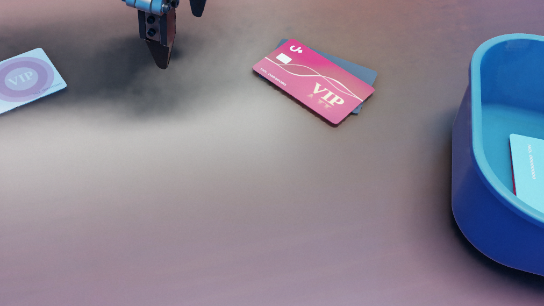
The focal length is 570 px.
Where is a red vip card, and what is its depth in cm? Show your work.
Pixel: (316, 78)
Endpoints: (272, 51), (355, 107)
Apparent span = sqrt((355 - 272)^2 + (107 - 51)^2) = 100 px
Physical span ≈ 8.5 cm
Depth = focal length * physical span / apparent span = 570 * 8.5 / 100 = 48.5 cm
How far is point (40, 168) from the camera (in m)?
0.398
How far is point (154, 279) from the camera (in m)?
0.347
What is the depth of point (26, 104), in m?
0.436
